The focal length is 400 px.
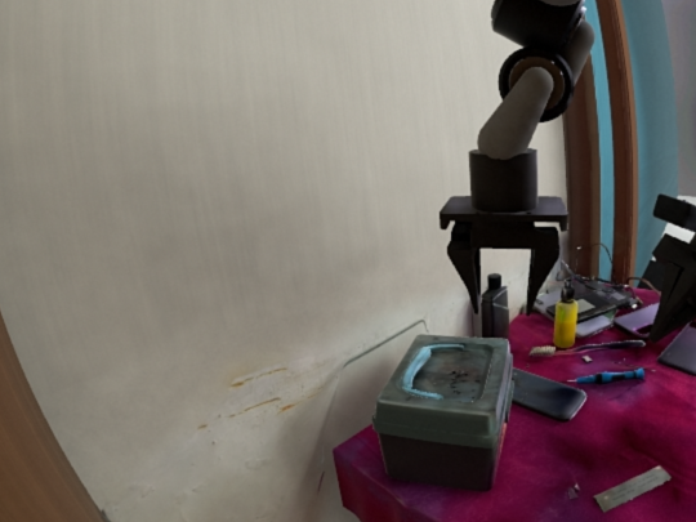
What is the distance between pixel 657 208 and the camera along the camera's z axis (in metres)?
0.29

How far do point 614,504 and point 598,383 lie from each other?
20.0 cm

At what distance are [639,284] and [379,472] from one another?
199.2 cm

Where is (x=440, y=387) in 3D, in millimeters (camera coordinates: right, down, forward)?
(87, 123, 370)

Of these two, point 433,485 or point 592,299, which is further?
point 592,299

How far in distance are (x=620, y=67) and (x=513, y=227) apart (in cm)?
65.1

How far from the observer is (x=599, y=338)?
0.56m

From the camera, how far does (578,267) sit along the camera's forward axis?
84.8 centimetres

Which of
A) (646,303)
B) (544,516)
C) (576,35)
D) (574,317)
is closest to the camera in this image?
(576,35)

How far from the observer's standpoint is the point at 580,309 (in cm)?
60.4

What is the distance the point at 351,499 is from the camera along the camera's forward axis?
0.44 metres

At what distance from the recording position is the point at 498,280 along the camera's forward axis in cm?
56.4

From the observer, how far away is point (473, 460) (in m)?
0.33

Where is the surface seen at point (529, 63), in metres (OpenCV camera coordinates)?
(0.128, -0.139, 0.242)

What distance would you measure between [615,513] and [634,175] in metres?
0.71

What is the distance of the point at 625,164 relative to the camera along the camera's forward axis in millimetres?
681

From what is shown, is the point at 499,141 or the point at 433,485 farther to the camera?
the point at 433,485
